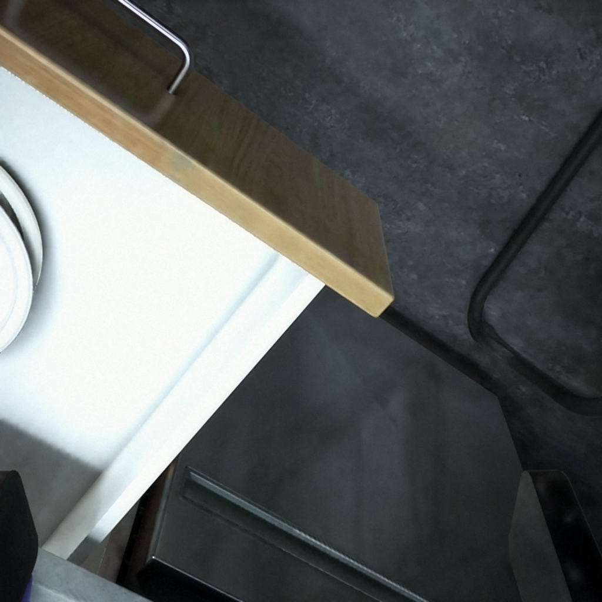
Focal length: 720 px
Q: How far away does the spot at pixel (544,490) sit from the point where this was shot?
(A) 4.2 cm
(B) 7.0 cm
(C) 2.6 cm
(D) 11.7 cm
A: D
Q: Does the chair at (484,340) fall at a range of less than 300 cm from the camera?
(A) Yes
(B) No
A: A
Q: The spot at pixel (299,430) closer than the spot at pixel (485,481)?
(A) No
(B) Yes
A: B
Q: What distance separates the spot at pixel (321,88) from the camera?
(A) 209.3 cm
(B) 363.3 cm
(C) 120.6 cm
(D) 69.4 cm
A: C
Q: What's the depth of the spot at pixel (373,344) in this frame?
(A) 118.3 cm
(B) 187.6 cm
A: A
